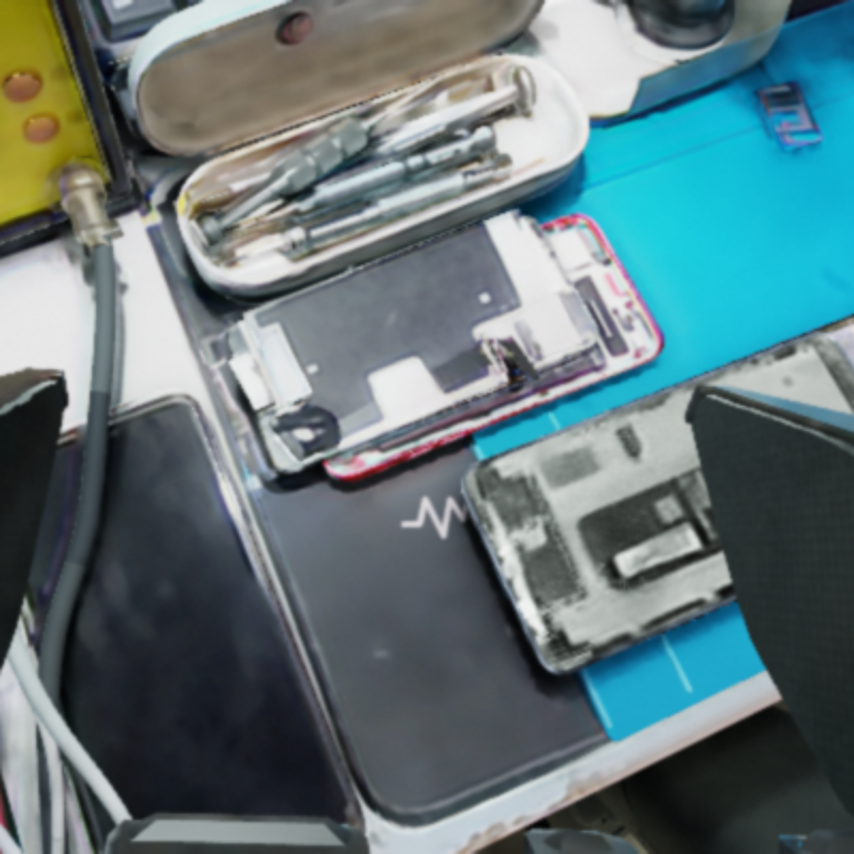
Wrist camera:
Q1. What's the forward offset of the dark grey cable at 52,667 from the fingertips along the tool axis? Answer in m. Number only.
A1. 0.070

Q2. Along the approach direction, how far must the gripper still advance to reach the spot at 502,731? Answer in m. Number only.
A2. 0.069

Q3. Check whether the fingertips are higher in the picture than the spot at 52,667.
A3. yes

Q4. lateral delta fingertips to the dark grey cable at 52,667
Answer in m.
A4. left 0.093

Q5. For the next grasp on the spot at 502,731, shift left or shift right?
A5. right

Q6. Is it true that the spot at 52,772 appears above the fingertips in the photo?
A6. no

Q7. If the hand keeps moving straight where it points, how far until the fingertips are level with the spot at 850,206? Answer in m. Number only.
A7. 0.232

